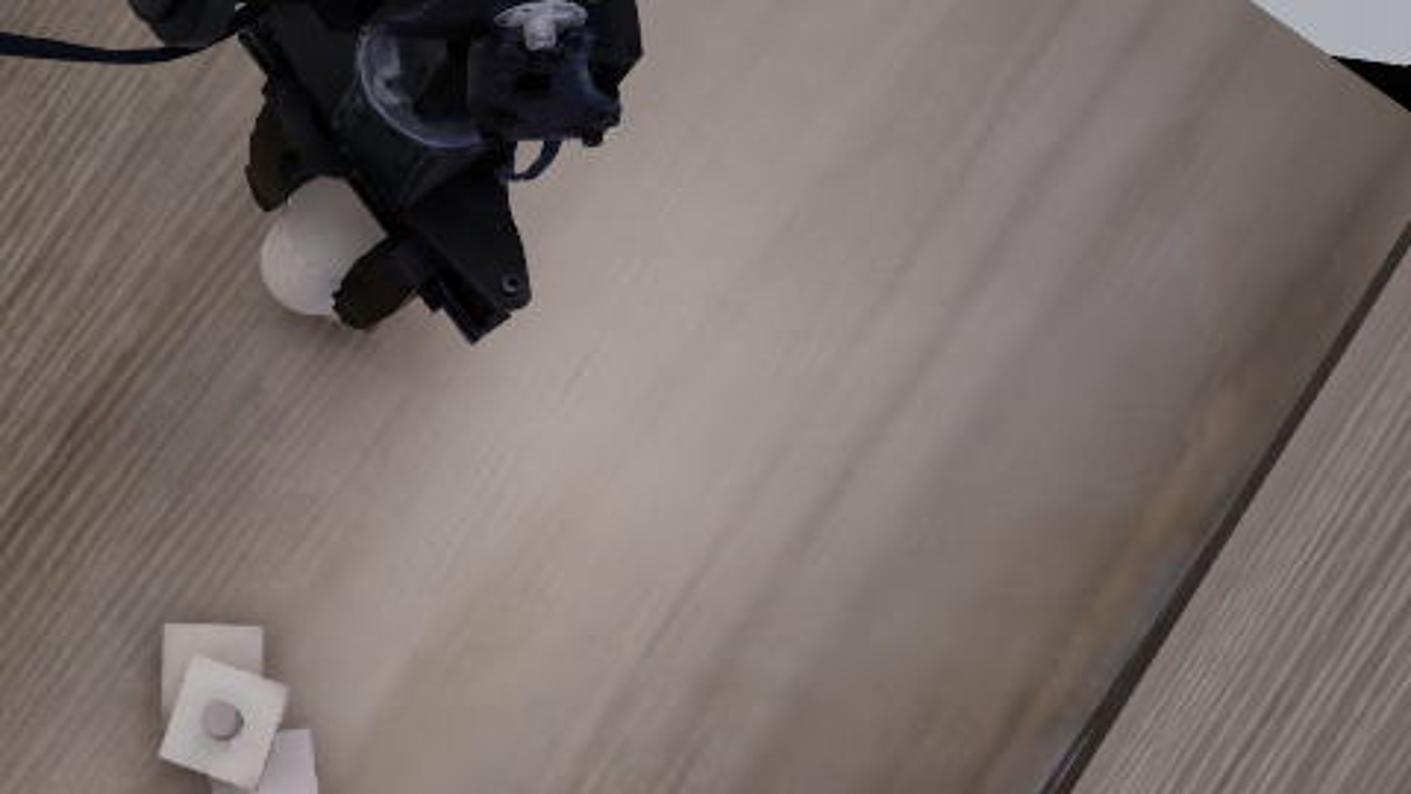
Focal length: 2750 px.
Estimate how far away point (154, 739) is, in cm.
80.9
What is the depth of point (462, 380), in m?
0.821
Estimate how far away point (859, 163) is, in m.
0.832
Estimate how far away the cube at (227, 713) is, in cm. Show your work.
True size ≈ 3.0 cm
Opposite edges: (207, 775), (242, 670)
Apparent size = sqrt((242 - 207)^2 + (775 - 670)^2) = 111 px
Depth = focal length * true size / apparent size = 2750 * 3.0 / 111 = 74.3 cm
